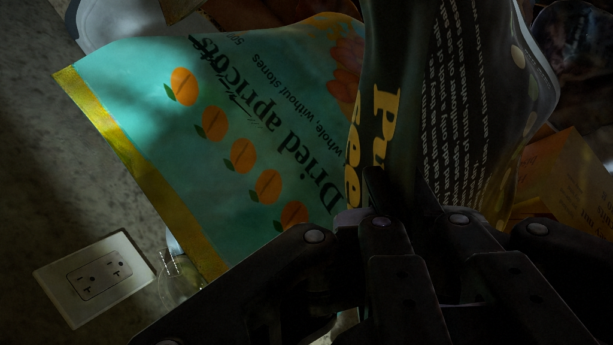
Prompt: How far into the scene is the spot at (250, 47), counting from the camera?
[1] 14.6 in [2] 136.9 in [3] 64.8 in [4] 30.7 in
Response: 1

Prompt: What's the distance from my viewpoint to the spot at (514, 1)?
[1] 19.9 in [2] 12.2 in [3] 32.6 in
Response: 2

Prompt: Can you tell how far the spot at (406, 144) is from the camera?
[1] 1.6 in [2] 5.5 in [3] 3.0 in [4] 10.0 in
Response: 2

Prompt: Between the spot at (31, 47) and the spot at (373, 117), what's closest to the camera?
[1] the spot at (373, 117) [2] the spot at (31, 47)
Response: 1

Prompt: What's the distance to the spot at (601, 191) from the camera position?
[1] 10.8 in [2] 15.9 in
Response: 2

